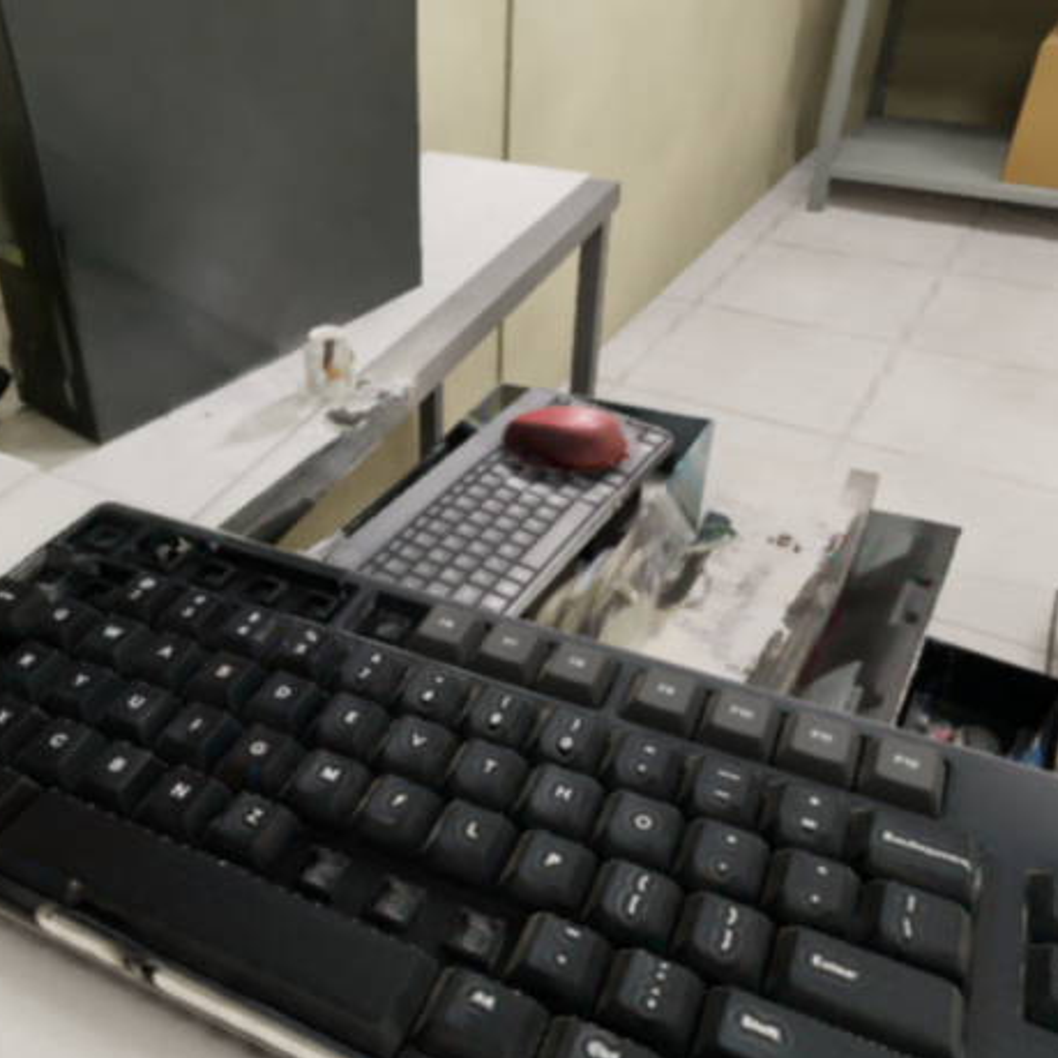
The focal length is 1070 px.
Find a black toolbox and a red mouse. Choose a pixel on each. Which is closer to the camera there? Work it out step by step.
Black toolbox: at (1026, 688), depth ≈ 115.3 cm
Red mouse: at (591, 432), depth ≈ 79.8 cm
Compare the depths: 79.8 < 115.3
Closer: red mouse
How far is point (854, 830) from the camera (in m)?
0.245
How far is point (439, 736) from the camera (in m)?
0.269
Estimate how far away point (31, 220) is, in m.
0.684
